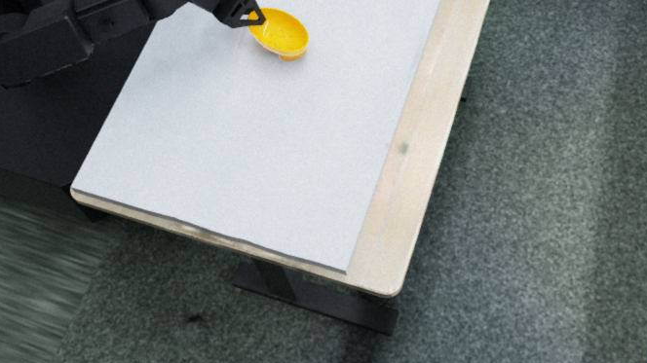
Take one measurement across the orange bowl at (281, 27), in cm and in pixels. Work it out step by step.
Actual span ≈ 8.0 cm
Edges: (270, 51), (292, 15)
Span in pixels = √((292 - 270)² + (51 - 15)²) = 42 px
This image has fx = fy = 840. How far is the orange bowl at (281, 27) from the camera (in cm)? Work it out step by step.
Depth = focal length · actual span / span in pixels = 840 · 8.0 / 42 = 160.0 cm
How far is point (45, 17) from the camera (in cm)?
135.5
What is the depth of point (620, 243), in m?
1.880
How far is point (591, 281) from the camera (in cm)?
184.6
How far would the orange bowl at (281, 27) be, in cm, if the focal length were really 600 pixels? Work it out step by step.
Depth = focal length · actual span / span in pixels = 600 · 8.0 / 42 = 114.3 cm
